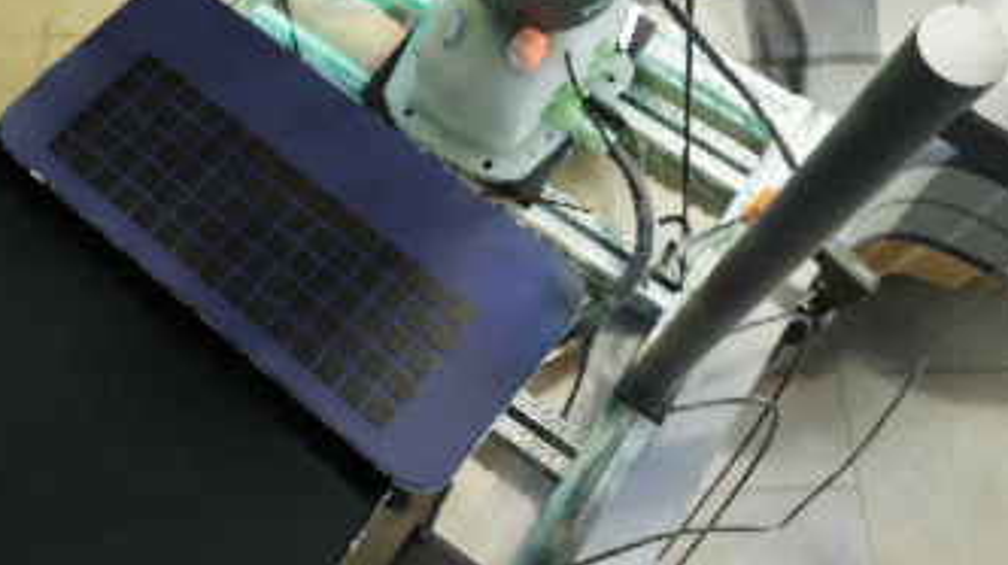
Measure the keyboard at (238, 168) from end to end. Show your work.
Physical size ≈ 37.1 cm
Endpoints: (83, 39), (515, 399)
Size in the image = √((515 − 83)² + (399 − 39)²) = 562 px
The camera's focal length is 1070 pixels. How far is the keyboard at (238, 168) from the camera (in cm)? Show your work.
Depth = focal length × physical size ÷ size in the image = 1070 × 37.1 ÷ 562 = 70.6 cm
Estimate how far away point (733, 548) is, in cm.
148.6
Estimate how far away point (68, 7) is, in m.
1.818
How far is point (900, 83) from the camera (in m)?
0.365
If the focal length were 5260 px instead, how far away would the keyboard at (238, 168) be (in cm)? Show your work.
Depth = focal length × physical size ÷ size in the image = 5260 × 37.1 ÷ 562 = 347.2 cm
